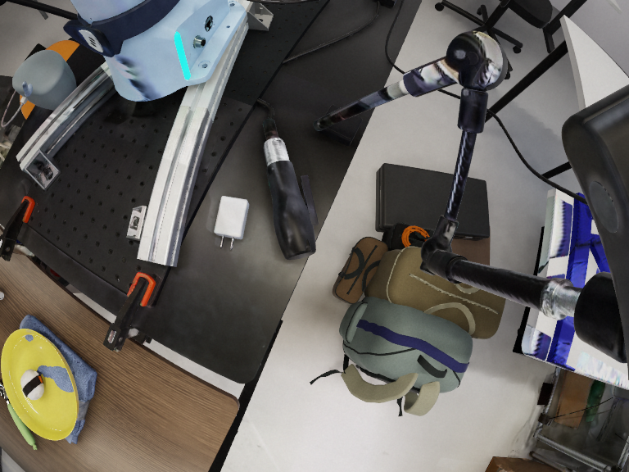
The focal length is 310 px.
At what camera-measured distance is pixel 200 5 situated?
280mm

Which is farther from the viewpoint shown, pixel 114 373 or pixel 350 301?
pixel 350 301

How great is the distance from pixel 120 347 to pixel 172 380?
0.09 m

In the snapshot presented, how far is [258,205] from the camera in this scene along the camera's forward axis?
15.36 inches

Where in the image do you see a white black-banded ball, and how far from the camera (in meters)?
(34, 392), 0.279 meters

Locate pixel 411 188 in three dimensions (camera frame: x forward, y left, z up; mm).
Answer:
(1095, -362, 175)

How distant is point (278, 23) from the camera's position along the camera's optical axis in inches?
17.03

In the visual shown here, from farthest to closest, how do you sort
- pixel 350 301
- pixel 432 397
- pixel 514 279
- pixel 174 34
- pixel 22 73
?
pixel 350 301 → pixel 432 397 → pixel 22 73 → pixel 174 34 → pixel 514 279

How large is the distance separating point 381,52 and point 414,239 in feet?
2.23

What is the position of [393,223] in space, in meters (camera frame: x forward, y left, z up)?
(1.064, -0.281, 0.045)

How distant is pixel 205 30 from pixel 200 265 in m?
0.31

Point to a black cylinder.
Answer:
[292,237]

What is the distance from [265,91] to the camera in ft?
1.38

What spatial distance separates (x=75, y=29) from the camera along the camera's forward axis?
0.674 feet

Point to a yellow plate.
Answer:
(57, 423)

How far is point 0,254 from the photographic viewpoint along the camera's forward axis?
29.2 centimetres

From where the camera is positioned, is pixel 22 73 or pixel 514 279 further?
pixel 22 73

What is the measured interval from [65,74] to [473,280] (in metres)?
0.58

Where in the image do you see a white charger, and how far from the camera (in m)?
(228, 211), 0.362 m

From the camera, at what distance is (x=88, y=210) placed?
1.154 ft

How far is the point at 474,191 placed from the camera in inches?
44.37
